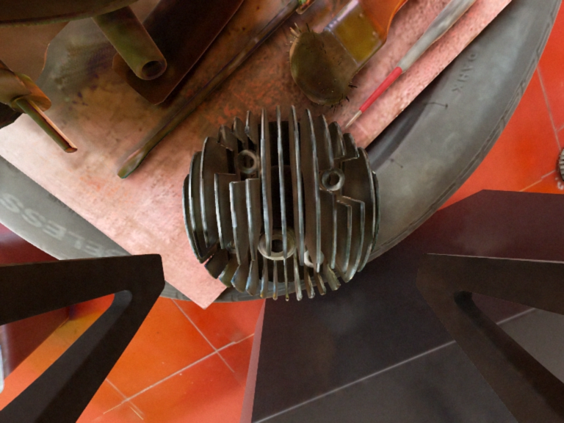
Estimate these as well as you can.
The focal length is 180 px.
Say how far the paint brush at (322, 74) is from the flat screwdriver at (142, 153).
5.7 inches
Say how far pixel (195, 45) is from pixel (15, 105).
4.0 inches
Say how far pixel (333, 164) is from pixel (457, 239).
11.9 inches
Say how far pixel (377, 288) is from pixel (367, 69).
10.2 inches
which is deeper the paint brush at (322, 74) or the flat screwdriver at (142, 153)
the flat screwdriver
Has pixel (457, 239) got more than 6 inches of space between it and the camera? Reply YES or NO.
YES
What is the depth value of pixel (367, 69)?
5.2 inches
